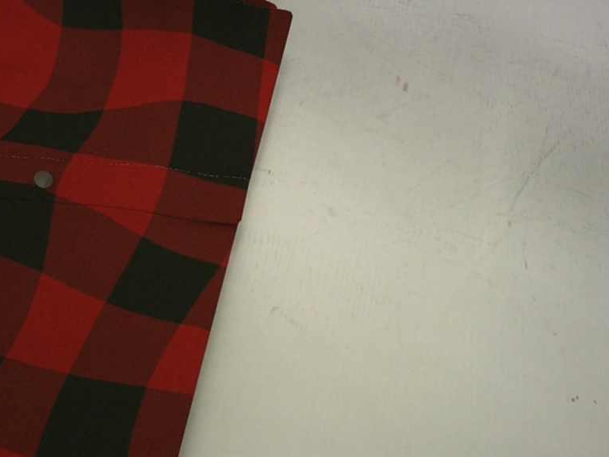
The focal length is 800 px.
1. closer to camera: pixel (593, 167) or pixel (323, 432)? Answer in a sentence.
Looking at pixel (593, 167) and pixel (323, 432), what sits nearer the lens is pixel (323, 432).
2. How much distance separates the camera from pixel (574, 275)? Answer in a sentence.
The camera sees pixel (574, 275) at a depth of 46.9 centimetres.
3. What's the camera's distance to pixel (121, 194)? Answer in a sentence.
Pixel (121, 194) sits 40.9 centimetres from the camera.
